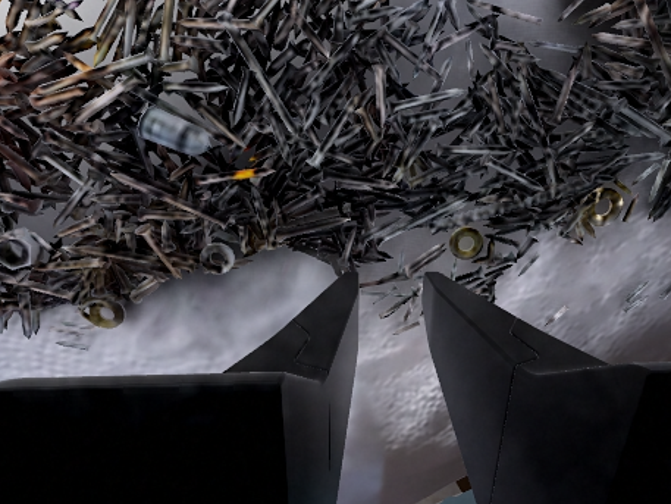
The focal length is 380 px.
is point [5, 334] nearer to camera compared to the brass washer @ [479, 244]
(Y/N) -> N
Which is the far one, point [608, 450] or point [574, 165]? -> Point [574, 165]
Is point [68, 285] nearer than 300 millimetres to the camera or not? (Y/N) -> Y
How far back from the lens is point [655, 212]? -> 125 millimetres
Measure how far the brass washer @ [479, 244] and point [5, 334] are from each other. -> 182 millimetres
